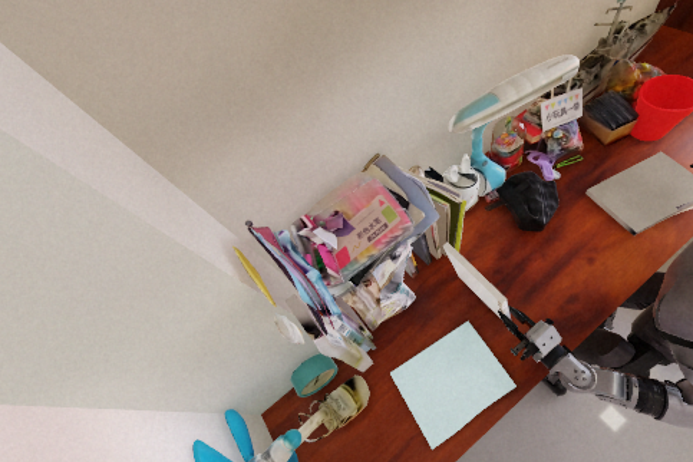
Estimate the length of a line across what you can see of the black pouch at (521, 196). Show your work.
True size ~ 16.2 cm
Edges: (502, 185), (553, 214)
Size in the image = sqrt((553 - 502)**2 + (214 - 185)**2) = 59 px
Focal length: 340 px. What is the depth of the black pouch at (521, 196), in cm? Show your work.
Depth = focal length * true size / size in the image = 340 * 16.2 / 59 = 93.4 cm
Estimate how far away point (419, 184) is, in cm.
74.2
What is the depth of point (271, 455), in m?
0.65
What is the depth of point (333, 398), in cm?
81.0
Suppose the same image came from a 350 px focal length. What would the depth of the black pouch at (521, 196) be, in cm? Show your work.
Depth = focal length * true size / size in the image = 350 * 16.2 / 59 = 96.1 cm
